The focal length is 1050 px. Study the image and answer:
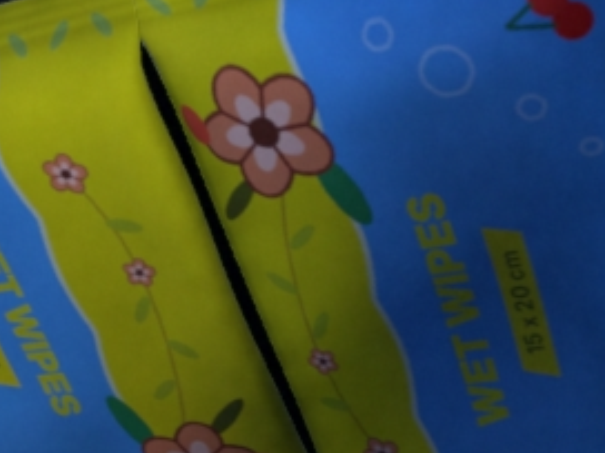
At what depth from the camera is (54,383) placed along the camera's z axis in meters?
0.222

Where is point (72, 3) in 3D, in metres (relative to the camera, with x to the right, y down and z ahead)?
(-0.039, -0.039, 0.187)

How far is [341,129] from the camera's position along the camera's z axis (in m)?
0.170

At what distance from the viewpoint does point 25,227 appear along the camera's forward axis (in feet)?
0.665

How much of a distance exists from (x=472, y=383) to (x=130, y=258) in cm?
6.7

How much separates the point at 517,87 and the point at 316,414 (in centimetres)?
8.0

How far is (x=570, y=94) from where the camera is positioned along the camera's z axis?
0.507ft

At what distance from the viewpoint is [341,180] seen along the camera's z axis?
0.174 metres

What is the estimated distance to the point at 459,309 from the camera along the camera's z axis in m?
0.181

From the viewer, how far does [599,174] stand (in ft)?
0.525

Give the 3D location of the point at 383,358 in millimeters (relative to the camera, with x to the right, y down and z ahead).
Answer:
(15, 24, 191)

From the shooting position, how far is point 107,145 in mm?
189

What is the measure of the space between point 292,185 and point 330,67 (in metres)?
0.023

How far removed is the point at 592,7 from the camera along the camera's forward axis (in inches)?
5.83

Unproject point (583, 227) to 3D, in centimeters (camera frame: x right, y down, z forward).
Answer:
(4.5, 0.0, 16.5)
